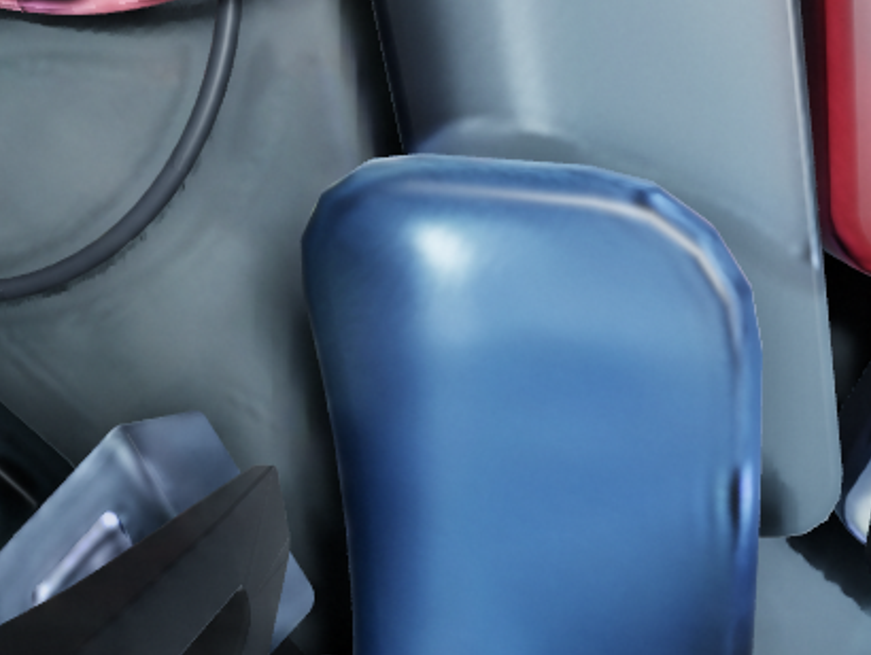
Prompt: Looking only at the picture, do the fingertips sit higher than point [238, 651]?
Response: yes

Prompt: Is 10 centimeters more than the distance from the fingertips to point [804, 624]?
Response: yes

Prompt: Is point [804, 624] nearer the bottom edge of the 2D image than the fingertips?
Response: yes

